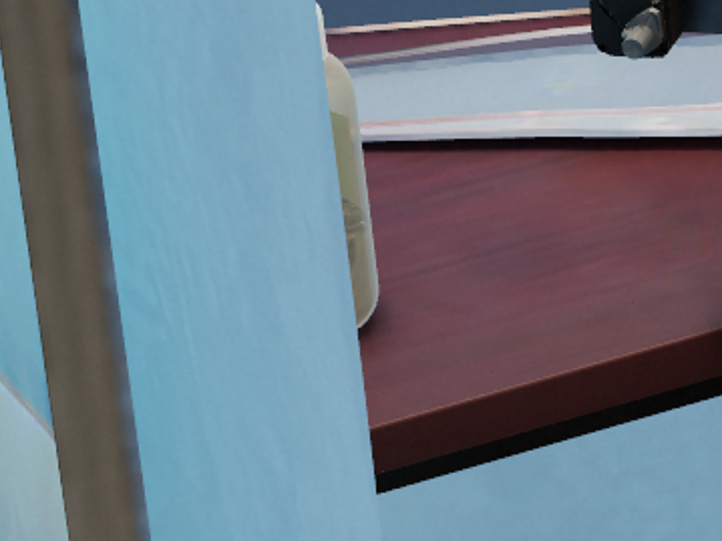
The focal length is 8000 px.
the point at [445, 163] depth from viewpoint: 2.85 m.
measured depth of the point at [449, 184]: 2.83 m.
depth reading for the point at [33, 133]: 2.23 m.
